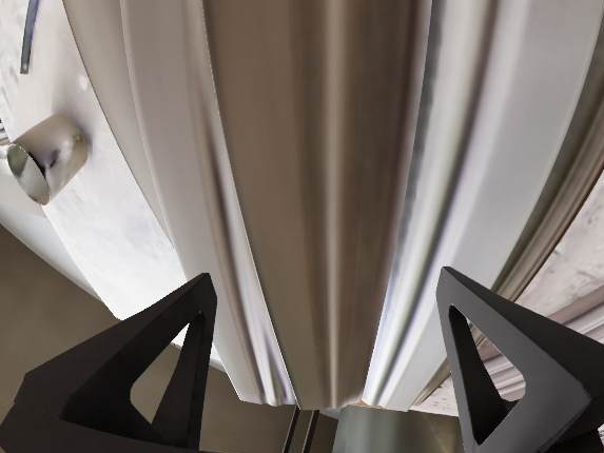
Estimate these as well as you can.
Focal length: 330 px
Operator: Are my fingertips within 40 millimetres of the wide dark brown moulding at x=296, y=134?
[A] No
[B] Yes
Robot: A
Operator: Identify the one nearer the gripper fingertips: the point at x=186, y=216 or the grey cup.
[A] the point at x=186, y=216
[B] the grey cup
Robot: A
Operator: Determine whether the point at x=546, y=235 is within 300 millimetres of the end-effector fingertips.
[A] Yes
[B] No
Robot: A
